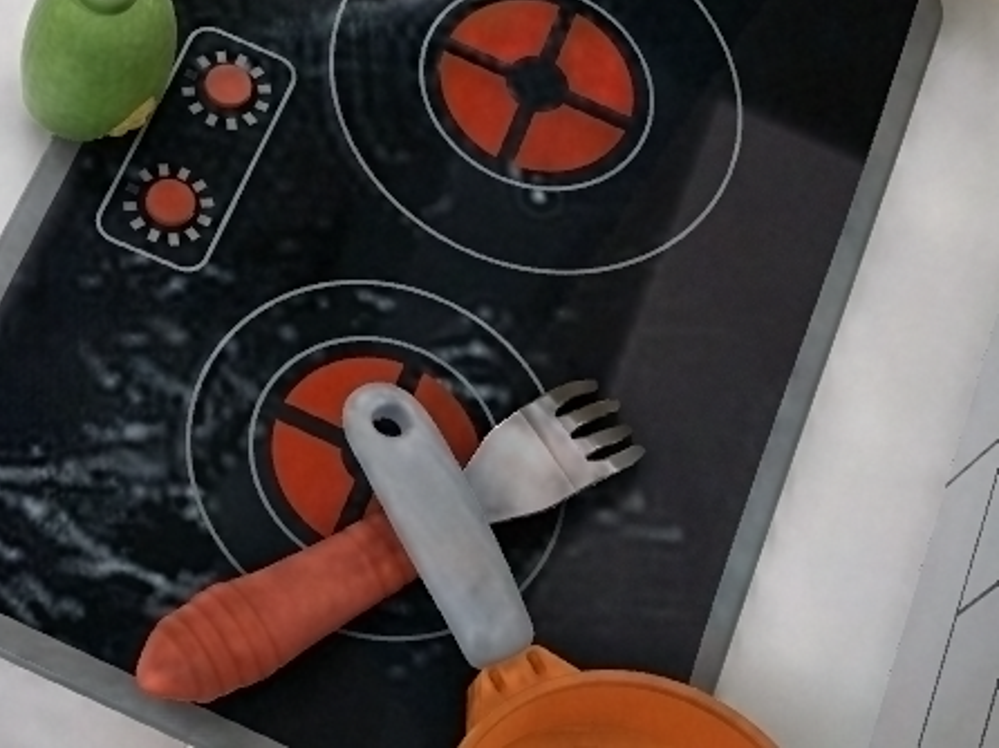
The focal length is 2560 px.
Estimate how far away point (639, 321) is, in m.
0.617
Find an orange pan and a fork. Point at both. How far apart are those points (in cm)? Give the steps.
Orange pan: at (431, 498), depth ≈ 55.2 cm
Fork: at (272, 599), depth ≈ 55.7 cm
Offset across the image ≈ 4.1 cm
Depth offset = 55.7 - 55.2 = 0.5 cm
Straight-line distance = √(offset across the image² + depth offset²) = √(4.1² + 0.5²) = 4.1 cm
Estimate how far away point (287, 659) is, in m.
0.556
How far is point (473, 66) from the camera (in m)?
0.643
